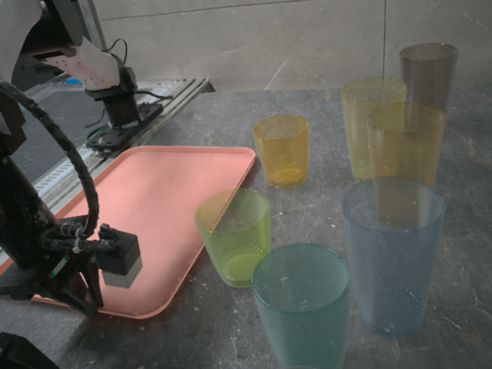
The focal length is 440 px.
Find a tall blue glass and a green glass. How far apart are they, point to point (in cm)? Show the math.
Tall blue glass: pixel (407, 222), depth ≈ 42.4 cm
Green glass: pixel (231, 233), depth ≈ 45.5 cm
Difference across the image ≈ 17.1 cm
Depth difference = 45.5 − 42.4 = 3.1 cm
Straight-line distance = √(difference across the image² + depth difference²) = √(17.1² + 3.1²) = 17.4 cm
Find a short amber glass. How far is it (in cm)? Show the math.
Pixel: (284, 158)
Opposite edges: (280, 114), (280, 188)
Size in the image = 188 − 114 = 74 px
Real size ≈ 11.6 cm
Depth = focal length × real size ÷ size in the image = 440 × 11.6 ÷ 74 = 69.0 cm
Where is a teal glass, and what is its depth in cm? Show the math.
Pixel: (314, 338)
Opposite edges: (257, 305), (350, 305)
Size in the image = 350 − 257 = 93 px
Real size ≈ 7.3 cm
Depth = focal length × real size ÷ size in the image = 440 × 7.3 ÷ 93 = 34.5 cm
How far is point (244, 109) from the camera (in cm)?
96.6
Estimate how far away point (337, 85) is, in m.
1.068
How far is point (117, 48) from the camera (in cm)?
121.1
